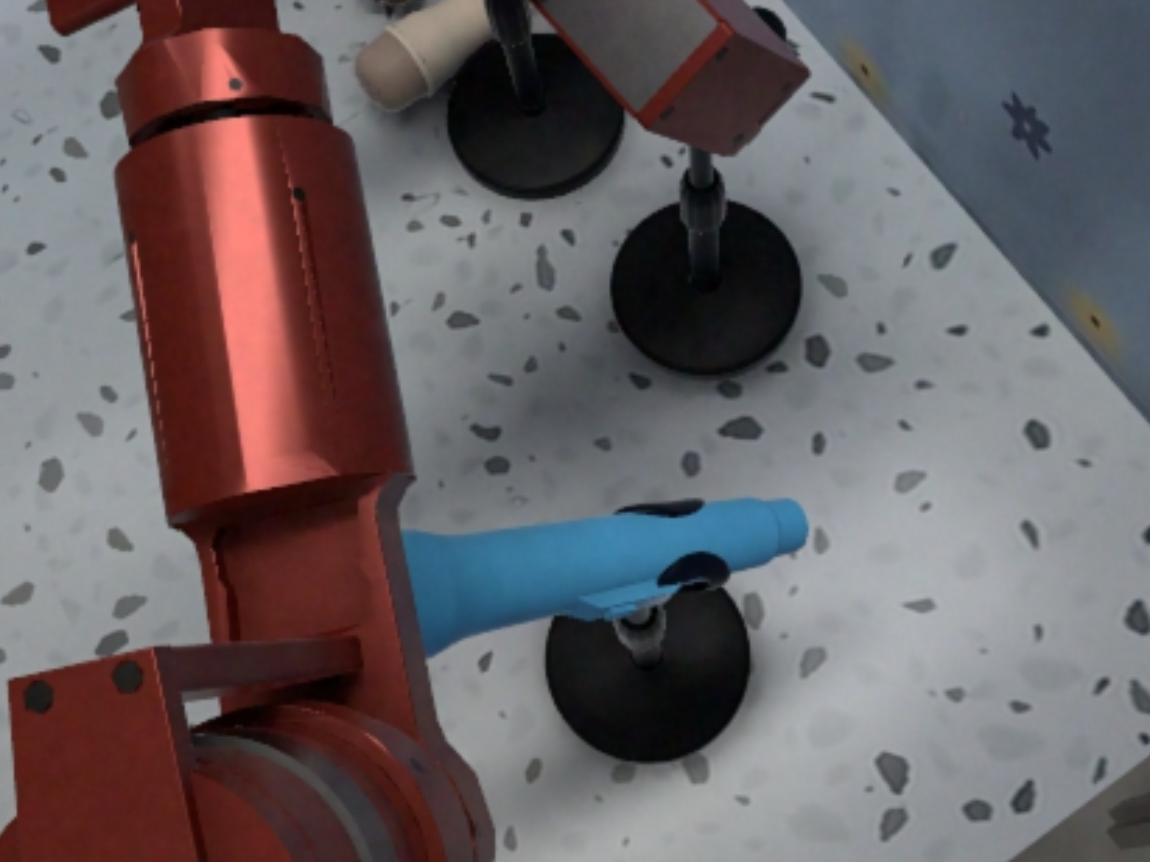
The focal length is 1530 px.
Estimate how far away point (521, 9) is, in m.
0.841
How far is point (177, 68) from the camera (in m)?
0.365
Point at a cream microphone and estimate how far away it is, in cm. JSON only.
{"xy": [401, 60], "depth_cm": 94.1}
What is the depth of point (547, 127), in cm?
94.7
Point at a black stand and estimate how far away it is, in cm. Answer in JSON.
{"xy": [714, 272], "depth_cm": 87.1}
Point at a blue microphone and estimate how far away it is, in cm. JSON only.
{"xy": [633, 549], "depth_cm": 57.6}
